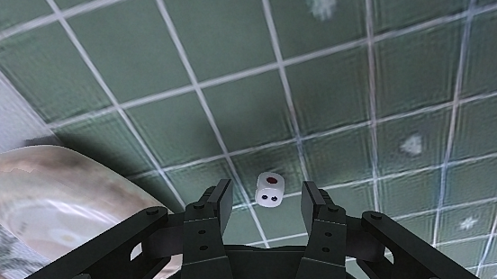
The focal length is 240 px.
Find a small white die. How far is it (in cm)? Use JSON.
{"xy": [271, 182], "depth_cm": 16.2}
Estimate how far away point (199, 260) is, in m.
0.067
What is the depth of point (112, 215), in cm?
13.7
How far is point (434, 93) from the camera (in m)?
0.140
